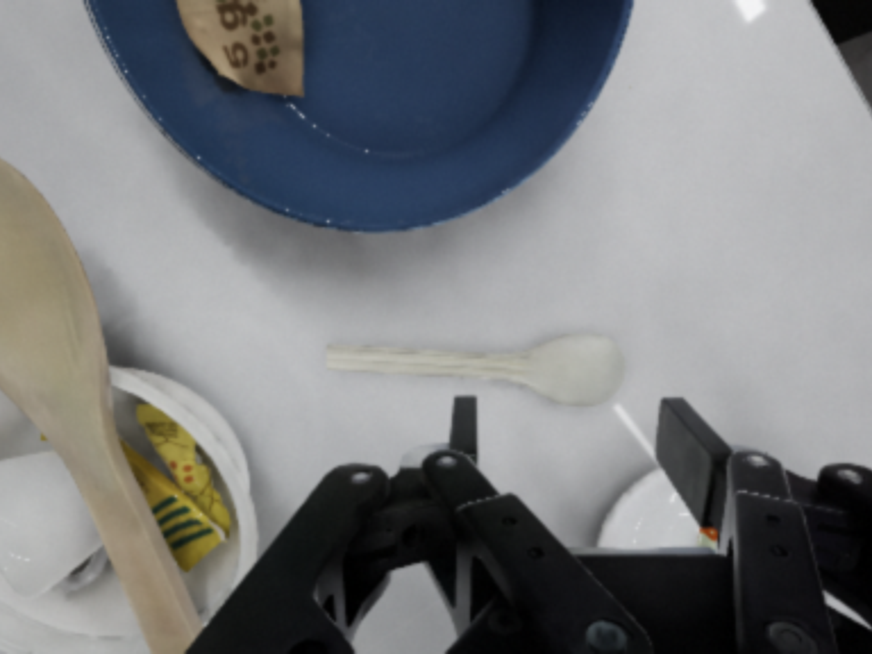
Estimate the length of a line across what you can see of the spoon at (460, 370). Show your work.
Actual size ≈ 15.1 cm
Edge pixels: (327, 370), (626, 370)
Size in pixels = 626 - 327 = 299 px
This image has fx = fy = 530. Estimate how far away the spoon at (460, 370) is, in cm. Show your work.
Distance = focal length × actual size / size in pixels = 530 × 15.1 / 299 = 26.8 cm
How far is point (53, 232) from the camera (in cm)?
18.7
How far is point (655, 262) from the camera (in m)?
0.260
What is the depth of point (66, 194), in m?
0.245
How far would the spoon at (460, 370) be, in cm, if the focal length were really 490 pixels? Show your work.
Distance = focal length × actual size / size in pixels = 490 × 15.1 / 299 = 24.7 cm
